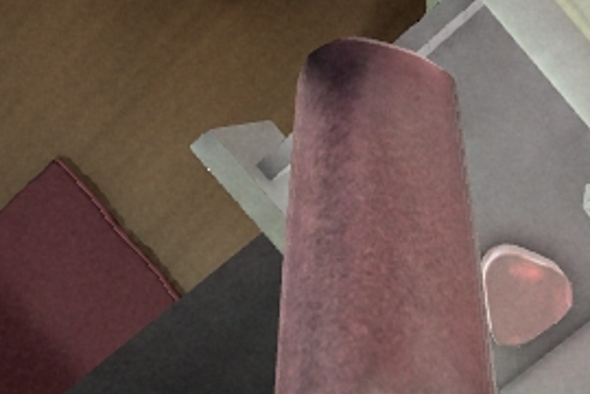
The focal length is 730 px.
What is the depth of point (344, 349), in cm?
14.9
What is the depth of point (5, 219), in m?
0.998
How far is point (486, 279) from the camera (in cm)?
44.3
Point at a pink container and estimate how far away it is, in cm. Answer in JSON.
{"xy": [416, 360], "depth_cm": 15.6}
